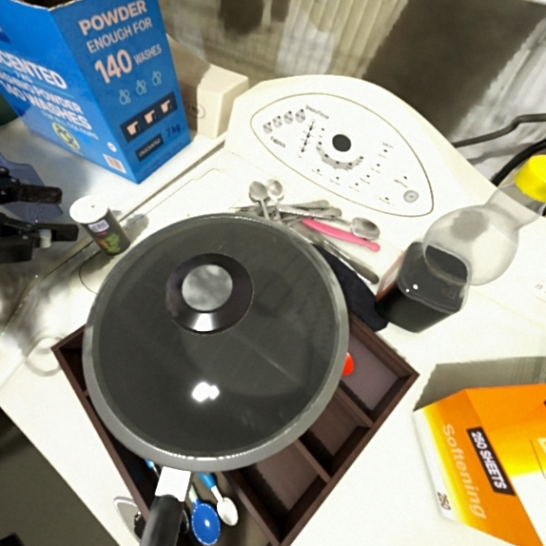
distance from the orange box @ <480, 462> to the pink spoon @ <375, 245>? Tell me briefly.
~303 millimeters

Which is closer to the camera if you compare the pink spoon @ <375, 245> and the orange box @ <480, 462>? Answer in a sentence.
The orange box is closer to the camera.

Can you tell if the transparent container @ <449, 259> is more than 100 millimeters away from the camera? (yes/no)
Yes.

